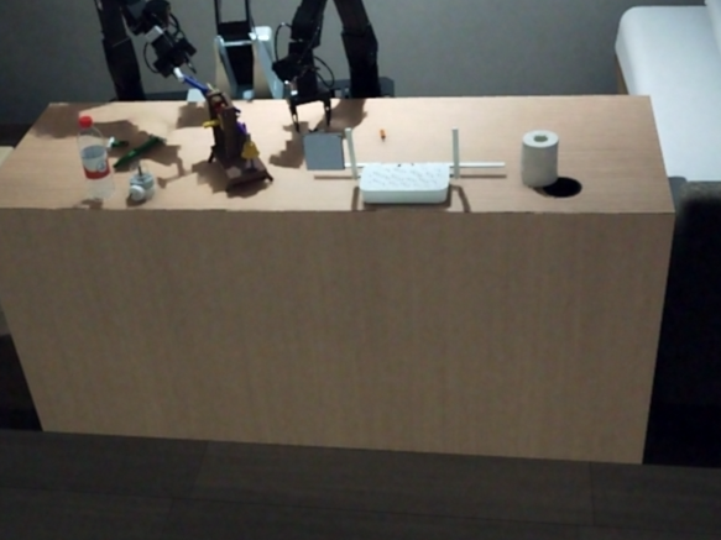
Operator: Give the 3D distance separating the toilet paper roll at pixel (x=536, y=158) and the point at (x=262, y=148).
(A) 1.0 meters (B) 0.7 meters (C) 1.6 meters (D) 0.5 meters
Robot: (B)
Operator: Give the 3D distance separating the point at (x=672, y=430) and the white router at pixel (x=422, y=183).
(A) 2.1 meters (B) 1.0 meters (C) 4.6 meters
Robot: (B)
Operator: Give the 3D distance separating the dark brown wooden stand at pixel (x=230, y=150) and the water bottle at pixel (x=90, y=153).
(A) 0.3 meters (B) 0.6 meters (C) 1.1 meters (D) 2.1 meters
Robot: (A)
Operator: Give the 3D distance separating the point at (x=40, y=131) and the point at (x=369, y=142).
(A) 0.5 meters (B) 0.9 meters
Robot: (B)
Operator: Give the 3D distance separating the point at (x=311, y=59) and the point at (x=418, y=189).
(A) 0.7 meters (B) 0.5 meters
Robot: (B)
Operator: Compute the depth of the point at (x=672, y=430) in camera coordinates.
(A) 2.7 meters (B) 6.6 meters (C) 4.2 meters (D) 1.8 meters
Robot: (A)
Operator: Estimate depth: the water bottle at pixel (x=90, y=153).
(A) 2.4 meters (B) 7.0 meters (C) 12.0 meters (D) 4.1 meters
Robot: (A)
